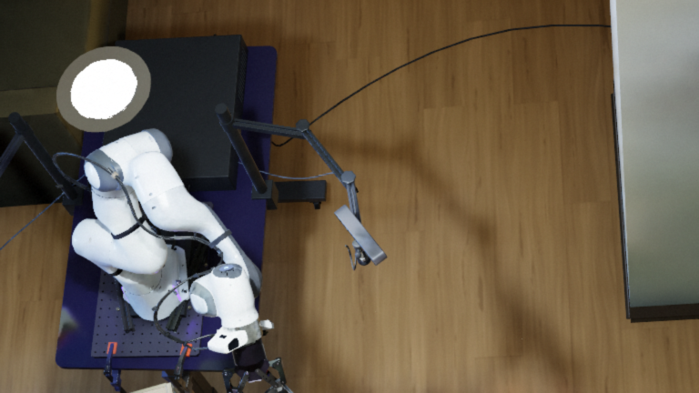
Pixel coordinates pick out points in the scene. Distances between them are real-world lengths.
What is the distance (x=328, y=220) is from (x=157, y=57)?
3.164ft

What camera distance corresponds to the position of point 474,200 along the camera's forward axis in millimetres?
5260

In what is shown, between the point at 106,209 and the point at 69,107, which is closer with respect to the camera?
the point at 69,107

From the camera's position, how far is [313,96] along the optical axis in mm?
5537

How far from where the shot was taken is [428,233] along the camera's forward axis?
523.8cm

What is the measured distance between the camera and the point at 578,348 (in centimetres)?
497.9

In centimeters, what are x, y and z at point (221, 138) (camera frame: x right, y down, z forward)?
(-35.8, -16.2, 448.7)

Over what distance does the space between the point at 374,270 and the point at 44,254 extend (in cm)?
114.6

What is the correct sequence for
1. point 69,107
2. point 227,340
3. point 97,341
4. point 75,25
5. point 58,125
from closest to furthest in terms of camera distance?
point 69,107, point 227,340, point 97,341, point 58,125, point 75,25

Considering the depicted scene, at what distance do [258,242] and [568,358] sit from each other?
1.140 m

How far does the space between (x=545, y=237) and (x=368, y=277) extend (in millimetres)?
587

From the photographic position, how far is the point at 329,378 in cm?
507.8

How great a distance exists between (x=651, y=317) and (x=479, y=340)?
1.767 feet

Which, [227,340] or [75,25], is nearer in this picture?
[227,340]

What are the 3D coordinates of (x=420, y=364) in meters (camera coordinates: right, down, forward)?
(0.222, 0.529, 5.047)

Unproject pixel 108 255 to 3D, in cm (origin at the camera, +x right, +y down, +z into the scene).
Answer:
(-60.6, 14.8, 403.5)

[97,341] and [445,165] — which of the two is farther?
[445,165]

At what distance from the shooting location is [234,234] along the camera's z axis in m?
4.451

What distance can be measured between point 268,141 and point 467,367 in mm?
1023

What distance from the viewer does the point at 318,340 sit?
5142 mm

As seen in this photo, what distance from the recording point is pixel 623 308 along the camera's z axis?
5.010 m

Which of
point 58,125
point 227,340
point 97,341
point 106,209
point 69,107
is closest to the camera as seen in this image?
point 69,107

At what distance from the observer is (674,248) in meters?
4.501
